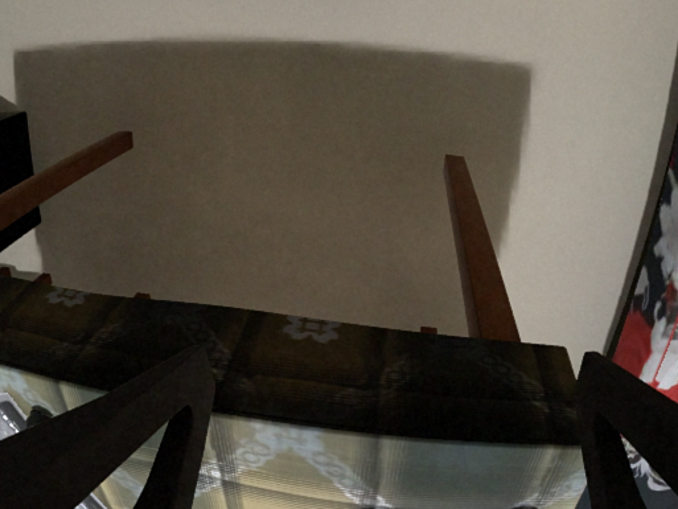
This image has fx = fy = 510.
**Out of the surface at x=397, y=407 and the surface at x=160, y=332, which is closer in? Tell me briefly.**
The nearer one is the surface at x=397, y=407.

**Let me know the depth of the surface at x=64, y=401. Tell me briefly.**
Around 37.4 cm.

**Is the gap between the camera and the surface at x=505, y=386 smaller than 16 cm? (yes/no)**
No.

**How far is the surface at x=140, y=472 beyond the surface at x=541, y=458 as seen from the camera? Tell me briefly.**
Estimated 6.9 cm.

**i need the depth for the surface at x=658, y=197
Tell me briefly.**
107.9 cm.

